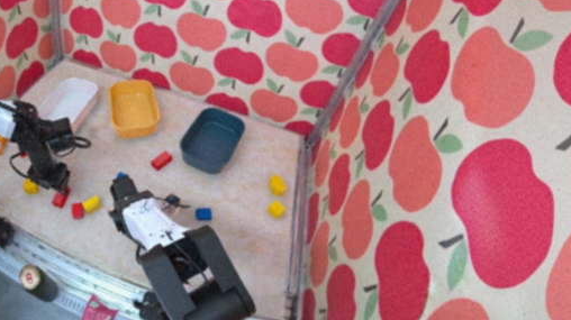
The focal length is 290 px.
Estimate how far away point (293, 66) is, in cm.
98.9
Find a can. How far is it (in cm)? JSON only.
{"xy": [41, 288], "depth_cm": 37.1}
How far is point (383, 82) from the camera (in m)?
0.698
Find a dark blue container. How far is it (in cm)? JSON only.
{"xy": [210, 146], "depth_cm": 93.7}
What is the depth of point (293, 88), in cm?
104.8
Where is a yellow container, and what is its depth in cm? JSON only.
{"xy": [134, 116], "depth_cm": 89.7}
